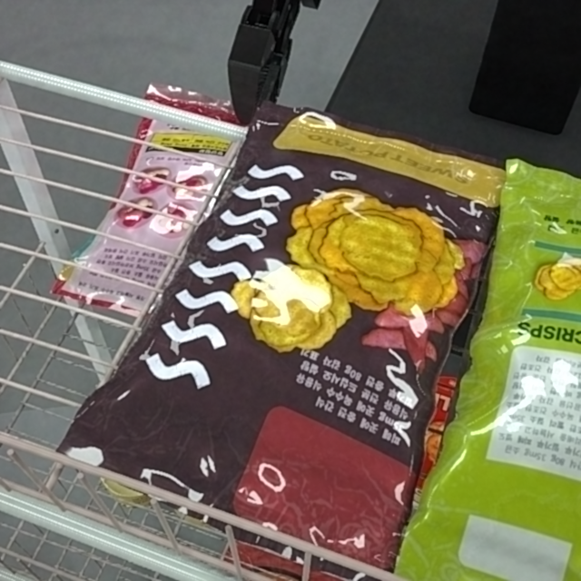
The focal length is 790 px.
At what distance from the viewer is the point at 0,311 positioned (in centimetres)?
140.7

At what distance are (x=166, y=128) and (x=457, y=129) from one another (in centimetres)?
67.9

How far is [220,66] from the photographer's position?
68.78 inches

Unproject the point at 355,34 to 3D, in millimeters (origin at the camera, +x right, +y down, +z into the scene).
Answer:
(148, -582, 1806)

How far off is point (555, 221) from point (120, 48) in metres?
1.563

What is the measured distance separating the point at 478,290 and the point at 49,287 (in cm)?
77.2

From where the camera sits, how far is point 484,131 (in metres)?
1.229

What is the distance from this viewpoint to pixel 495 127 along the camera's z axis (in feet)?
4.048

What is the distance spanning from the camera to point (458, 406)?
1.136ft

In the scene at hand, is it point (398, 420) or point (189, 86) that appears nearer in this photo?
point (398, 420)

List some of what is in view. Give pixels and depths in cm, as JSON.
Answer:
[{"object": "white wire rack", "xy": [192, 567], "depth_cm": 33.5}]

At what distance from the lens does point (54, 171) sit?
62.31 inches

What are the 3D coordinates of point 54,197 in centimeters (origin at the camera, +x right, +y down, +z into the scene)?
(-45.9, -18.1, 154.7)

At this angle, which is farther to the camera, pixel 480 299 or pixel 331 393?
pixel 480 299

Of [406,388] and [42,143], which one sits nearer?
[406,388]

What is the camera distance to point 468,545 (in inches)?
11.96

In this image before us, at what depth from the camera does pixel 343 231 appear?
15.01 inches

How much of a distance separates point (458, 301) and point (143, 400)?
0.502ft
